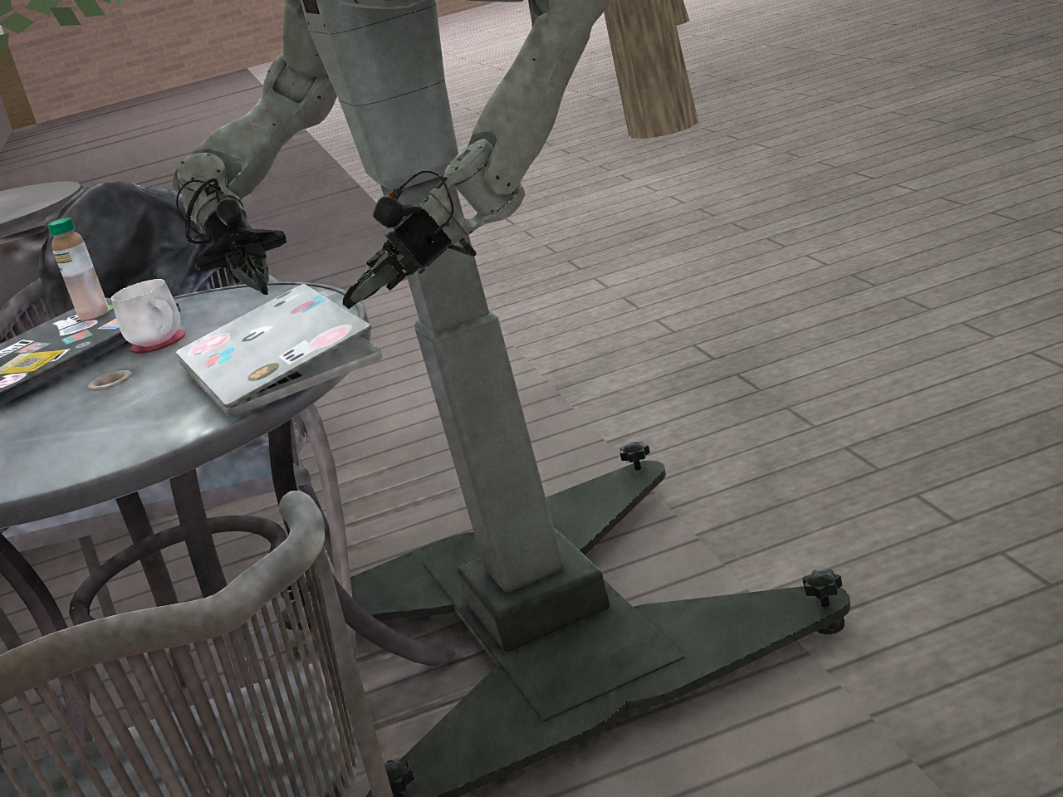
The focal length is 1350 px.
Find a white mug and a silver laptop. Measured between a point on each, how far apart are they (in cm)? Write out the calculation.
White mug: at (148, 321), depth ≈ 211.2 cm
Silver laptop: at (277, 359), depth ≈ 181.6 cm
Gap across the image ≈ 26.8 cm
Depth gap = 211.2 - 181.6 = 29.6 cm
Total distance = √(gap across the image² + depth gap²) = √(26.8² + 29.6²) = 39.9 cm
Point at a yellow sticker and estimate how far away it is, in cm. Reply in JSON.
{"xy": [31, 363], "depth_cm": 212.9}
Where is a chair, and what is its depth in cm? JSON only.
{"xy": [268, 750], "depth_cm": 134.3}
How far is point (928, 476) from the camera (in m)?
2.698
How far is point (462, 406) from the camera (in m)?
2.226
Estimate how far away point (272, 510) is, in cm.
328.3
